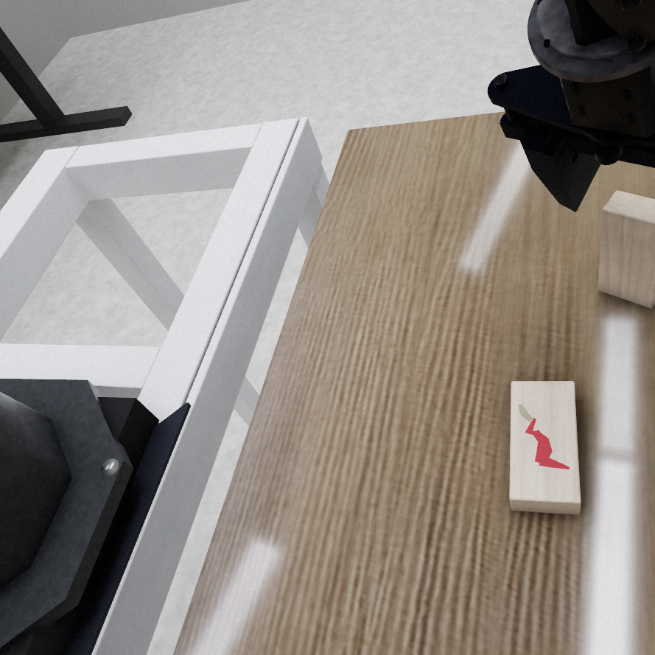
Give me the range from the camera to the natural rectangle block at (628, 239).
274 mm.

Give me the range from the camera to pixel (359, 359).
335 mm.

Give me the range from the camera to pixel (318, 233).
408 mm.

